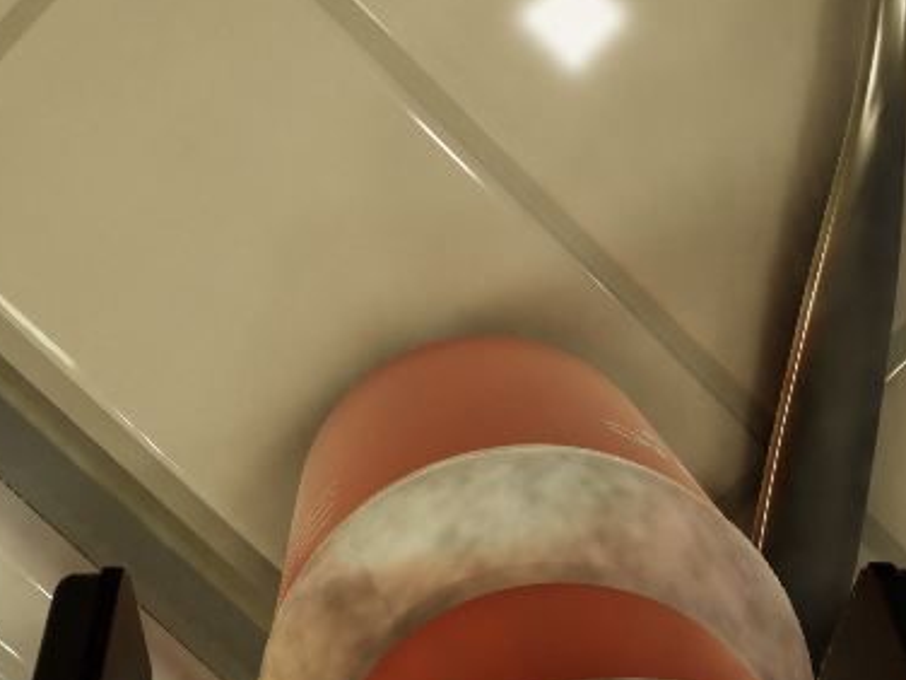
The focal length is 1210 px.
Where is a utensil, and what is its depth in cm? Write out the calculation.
Pixel: (806, 454)
Opposite edges: (809, 270), (898, 285)
Size in pixels = √((898 − 809)² + (285 − 270)²) = 90 px
True size ≈ 1.1 cm
Depth = focal length × true size / size in pixels = 1210 × 1.1 / 90 = 14.8 cm
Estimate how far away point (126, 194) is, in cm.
15.1
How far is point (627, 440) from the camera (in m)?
0.11
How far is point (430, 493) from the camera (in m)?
0.10
